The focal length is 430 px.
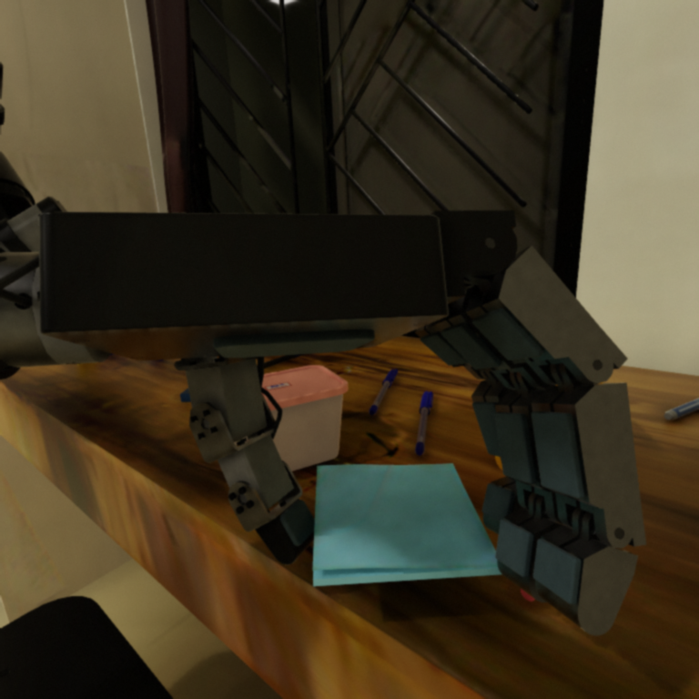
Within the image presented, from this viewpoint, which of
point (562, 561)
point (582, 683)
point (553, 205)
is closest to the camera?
point (562, 561)

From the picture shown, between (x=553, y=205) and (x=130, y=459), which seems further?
(x=553, y=205)

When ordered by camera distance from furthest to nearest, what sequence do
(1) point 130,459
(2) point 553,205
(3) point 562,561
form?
(2) point 553,205 → (1) point 130,459 → (3) point 562,561

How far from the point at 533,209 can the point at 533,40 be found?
26.6 cm

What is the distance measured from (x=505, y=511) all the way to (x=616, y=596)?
68 millimetres

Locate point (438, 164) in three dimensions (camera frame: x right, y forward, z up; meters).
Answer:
(0.177, 0.854, 0.370)

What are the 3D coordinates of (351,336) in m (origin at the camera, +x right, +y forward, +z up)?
(0.001, 0.156, 0.005)

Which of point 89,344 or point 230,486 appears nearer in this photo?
point 89,344

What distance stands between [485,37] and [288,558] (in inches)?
34.56

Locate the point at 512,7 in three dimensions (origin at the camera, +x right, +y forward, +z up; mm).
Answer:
(271, 709, 567)

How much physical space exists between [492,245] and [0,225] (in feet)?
1.745

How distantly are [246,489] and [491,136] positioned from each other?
2.577ft

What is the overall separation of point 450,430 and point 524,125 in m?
0.591

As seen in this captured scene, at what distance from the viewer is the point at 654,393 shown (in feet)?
1.668

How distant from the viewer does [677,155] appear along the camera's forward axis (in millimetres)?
518

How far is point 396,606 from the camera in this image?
0.789ft

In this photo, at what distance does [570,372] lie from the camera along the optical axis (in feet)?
0.530

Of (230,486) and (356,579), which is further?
(230,486)

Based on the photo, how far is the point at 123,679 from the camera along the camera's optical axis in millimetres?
615

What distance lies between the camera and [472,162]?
0.810 metres

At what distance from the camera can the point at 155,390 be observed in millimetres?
603

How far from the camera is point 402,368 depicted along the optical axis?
64.7 cm

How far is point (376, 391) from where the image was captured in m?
0.558
